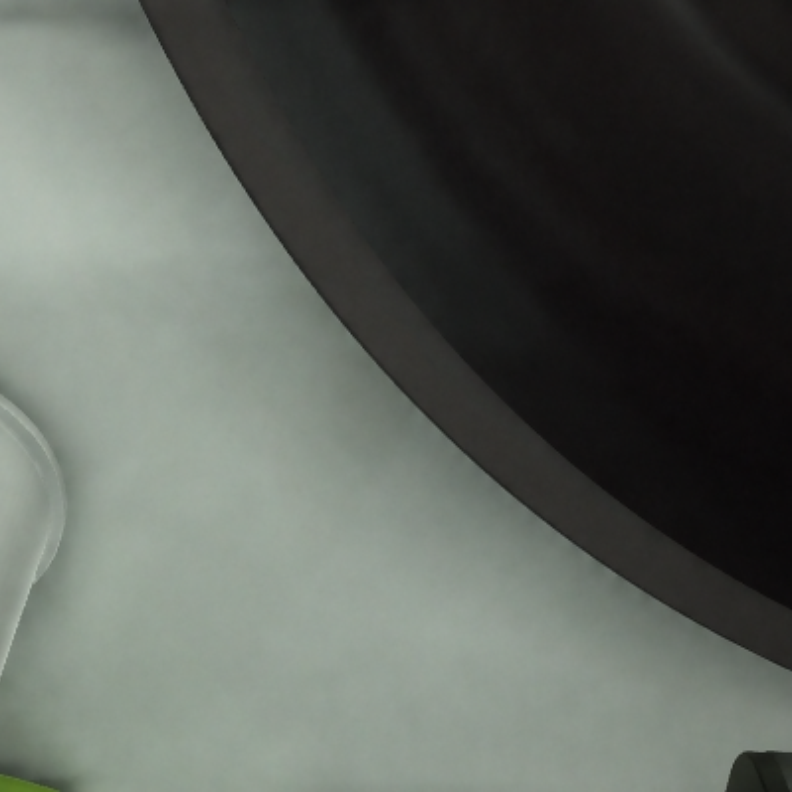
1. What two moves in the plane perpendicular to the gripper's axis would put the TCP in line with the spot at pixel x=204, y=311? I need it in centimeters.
0.4 cm left, 1.1 cm down
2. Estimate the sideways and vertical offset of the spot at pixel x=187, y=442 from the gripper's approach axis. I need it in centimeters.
0.7 cm left, 3.2 cm down
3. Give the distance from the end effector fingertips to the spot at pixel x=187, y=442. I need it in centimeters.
approx. 10.1 cm
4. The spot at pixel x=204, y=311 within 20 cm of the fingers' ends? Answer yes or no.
yes
